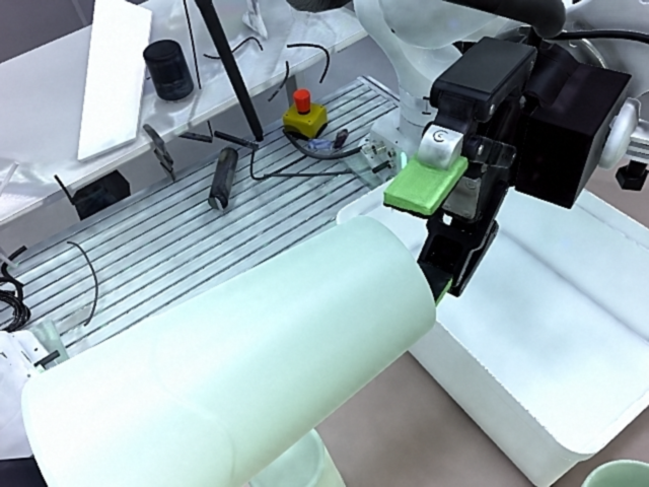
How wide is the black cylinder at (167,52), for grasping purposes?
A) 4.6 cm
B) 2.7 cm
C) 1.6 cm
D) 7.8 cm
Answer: D) 7.8 cm
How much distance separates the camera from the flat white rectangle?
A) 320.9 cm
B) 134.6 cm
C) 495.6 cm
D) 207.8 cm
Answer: B) 134.6 cm
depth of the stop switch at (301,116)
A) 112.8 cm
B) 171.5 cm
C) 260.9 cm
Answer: A) 112.8 cm
